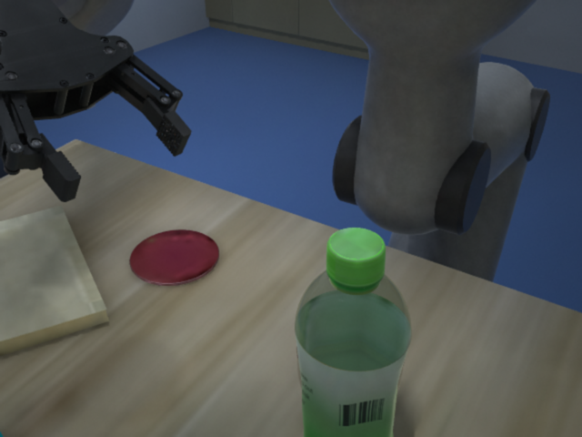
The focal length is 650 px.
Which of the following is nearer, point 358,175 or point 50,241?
point 50,241

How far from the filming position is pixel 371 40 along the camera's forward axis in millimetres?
604

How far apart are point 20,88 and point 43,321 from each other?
29.0 centimetres

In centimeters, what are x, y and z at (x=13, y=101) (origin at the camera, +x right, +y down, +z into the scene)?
(-14.0, -5.9, 32.9)

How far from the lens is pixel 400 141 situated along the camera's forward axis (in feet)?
2.15

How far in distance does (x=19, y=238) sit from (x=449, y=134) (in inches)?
17.62

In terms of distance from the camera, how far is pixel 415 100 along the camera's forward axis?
630 millimetres

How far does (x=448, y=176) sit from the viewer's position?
66.8cm

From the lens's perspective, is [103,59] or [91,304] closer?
[103,59]

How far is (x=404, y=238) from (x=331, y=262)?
0.67 m

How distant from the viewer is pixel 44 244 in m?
0.66

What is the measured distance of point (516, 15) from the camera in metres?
0.56

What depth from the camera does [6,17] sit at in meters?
0.35

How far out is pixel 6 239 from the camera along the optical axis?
66.3 centimetres

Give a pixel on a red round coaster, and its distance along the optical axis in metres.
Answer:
[157, 261], 0.652 metres

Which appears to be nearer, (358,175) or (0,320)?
(0,320)

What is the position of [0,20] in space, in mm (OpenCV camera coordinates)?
(-157, -107, 352)

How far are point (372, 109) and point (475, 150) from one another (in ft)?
0.38
